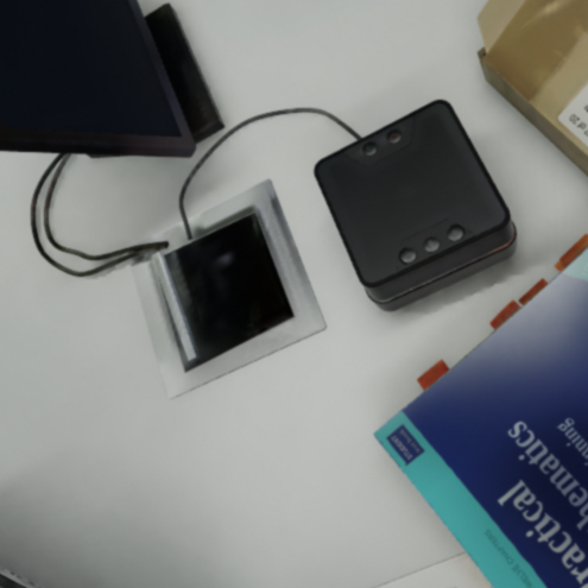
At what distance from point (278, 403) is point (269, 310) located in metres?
0.08

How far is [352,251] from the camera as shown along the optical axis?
504mm

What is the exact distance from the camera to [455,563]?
493 mm

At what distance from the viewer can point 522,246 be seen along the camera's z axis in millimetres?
531

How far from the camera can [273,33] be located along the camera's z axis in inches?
26.11

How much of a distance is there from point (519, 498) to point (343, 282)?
0.719 ft

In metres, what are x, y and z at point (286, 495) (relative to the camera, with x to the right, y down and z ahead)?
(-0.006, 0.161, 0.548)

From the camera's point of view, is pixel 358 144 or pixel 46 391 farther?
pixel 46 391

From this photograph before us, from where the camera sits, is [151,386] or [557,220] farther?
[151,386]

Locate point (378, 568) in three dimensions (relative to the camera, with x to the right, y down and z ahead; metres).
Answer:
(0.063, 0.204, 0.511)

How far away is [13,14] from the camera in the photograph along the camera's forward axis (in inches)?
22.23

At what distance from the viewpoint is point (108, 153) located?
0.55m

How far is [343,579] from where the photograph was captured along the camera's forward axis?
51.8 cm

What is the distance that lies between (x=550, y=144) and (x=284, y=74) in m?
0.26

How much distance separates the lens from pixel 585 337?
0.46 meters

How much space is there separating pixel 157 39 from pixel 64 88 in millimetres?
174

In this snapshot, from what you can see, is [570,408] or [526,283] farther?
[526,283]
